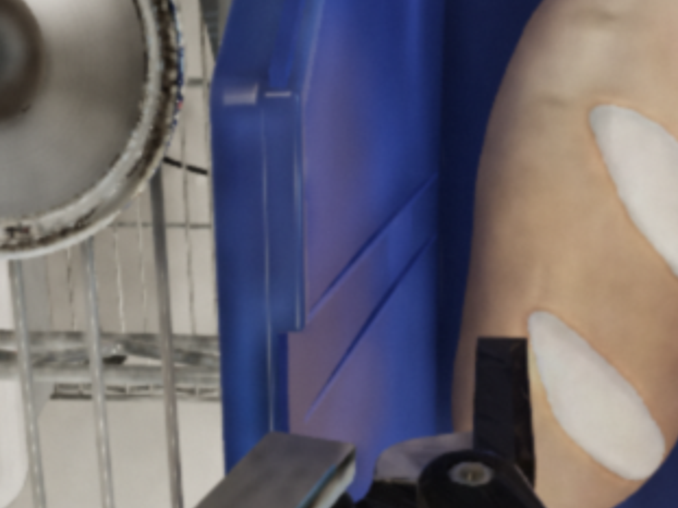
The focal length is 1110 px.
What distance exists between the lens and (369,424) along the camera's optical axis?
0.750 ft

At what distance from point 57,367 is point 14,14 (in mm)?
107

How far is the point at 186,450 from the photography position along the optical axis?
3.707 ft

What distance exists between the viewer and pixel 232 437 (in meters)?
0.168

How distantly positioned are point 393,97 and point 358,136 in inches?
1.32

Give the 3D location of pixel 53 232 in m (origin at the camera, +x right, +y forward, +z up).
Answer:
(-0.066, 0.272, 0.005)

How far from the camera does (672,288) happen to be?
0.231 meters

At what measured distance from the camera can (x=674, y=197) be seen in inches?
8.86

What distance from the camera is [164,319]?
311 mm

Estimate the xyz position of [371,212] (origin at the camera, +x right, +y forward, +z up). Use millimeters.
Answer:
(7, 219, 8)

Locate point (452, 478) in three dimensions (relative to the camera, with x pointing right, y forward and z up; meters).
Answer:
(0.012, 0.119, -0.024)

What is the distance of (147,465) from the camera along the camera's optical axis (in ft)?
3.742

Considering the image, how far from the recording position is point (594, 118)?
0.738 feet

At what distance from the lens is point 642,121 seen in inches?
8.78

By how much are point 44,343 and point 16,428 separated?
0.490m

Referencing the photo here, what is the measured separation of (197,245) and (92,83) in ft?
2.655
